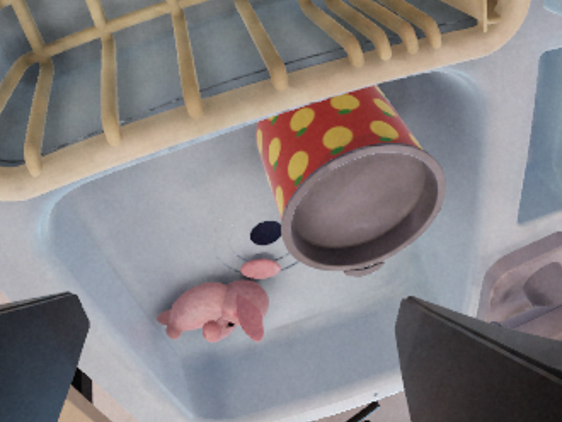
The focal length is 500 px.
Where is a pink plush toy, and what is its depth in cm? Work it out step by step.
Location: (229, 300)
Endpoints: (212, 282), (212, 342)
Apparent size = 342 - 282 = 60 px
True size: about 3.4 cm
Depth = focal length * true size / apparent size = 500 * 3.4 / 60 = 28.3 cm
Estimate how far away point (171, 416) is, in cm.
26.2
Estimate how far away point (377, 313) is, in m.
0.33
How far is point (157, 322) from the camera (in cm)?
28.4
